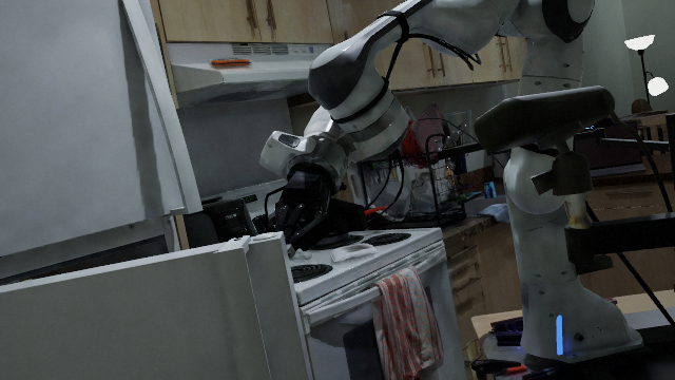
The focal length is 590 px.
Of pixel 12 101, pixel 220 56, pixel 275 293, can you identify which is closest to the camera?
pixel 275 293

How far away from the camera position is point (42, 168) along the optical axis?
1011 millimetres

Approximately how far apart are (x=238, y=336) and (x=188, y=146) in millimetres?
1615

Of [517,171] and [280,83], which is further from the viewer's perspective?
[280,83]

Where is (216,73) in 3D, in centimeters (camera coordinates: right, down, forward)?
(-35.5, -34.3, 173.4)

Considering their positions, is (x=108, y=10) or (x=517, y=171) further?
(x=108, y=10)

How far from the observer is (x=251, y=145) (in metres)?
2.379

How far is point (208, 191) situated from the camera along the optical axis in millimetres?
2204

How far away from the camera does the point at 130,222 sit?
43.97 inches

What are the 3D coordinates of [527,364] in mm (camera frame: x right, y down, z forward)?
(382, 350, 1184)

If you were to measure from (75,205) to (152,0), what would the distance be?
904 millimetres

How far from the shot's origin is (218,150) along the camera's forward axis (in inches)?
88.79

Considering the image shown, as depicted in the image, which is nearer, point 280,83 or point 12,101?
point 12,101

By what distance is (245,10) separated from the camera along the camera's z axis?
1998 millimetres

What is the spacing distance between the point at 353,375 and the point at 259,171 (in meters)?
0.987

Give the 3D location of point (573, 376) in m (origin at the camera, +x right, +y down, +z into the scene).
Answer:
(0.434, 0.342, 1.085)

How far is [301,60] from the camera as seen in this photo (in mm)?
2192

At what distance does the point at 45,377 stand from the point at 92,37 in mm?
655

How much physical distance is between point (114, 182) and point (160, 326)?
48.9 centimetres

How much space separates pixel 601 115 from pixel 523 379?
715mm

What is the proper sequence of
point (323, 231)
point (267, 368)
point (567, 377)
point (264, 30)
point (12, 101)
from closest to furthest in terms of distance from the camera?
point (267, 368)
point (323, 231)
point (12, 101)
point (567, 377)
point (264, 30)

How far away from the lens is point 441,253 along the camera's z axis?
210.0 centimetres

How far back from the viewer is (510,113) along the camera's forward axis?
41.4cm
